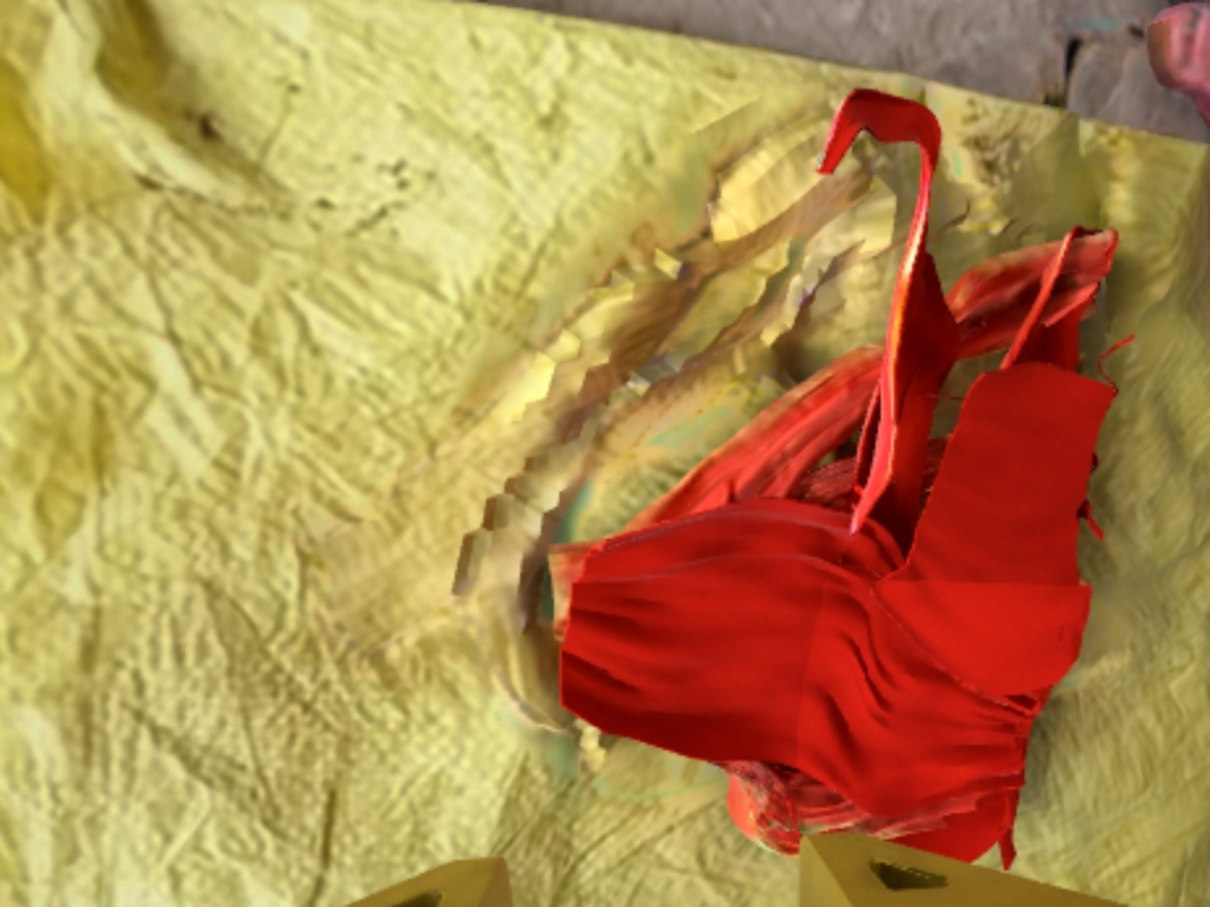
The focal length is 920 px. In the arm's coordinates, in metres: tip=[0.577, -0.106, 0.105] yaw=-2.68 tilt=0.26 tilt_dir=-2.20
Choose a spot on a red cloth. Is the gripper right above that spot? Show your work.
Red cloth: pixel (649, 612)
Spot straight below the gripper: (508, 544)
Error right in the image ≈ 0.026 m
Error up in the image ≈ -0.012 m
Image right, in the arm's axes = (cos(yaw), sin(yaw)) = (cos(-2.68), sin(-2.68)) = (-0.895, -0.445)
Image up, in the arm's axes = (-sin(yaw), cos(yaw)) = (0.445, -0.895)
Move = error right × image right + error up × image up = 0.026 × (-0.895, -0.445) + (-0.012) × (0.445, -0.895) = (-0.029, -0.001) m
Target = tip + move = (0.577, -0.106) + (-0.029, -0.001) = (0.548, -0.107) m
Length of the move = √((-0.029)² + (-0.001)²) = 0.029 m
Lined up (within 0.02 m)? 0.029 ≥ 0.02, so no
